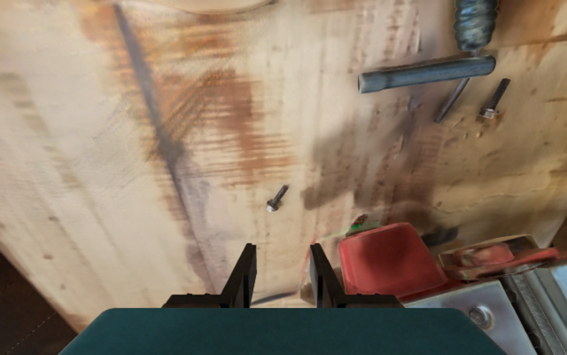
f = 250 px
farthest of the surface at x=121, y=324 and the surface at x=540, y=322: The surface at x=540, y=322.
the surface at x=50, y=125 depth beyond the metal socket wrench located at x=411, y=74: 3 centimeters.
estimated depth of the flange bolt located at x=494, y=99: 19 centimeters.
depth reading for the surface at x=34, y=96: 18 centimeters.
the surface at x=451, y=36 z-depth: 17 centimeters.
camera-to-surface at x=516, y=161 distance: 22 centimeters.
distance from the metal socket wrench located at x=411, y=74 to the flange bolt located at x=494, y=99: 8 centimeters.
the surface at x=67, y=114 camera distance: 19 centimeters.
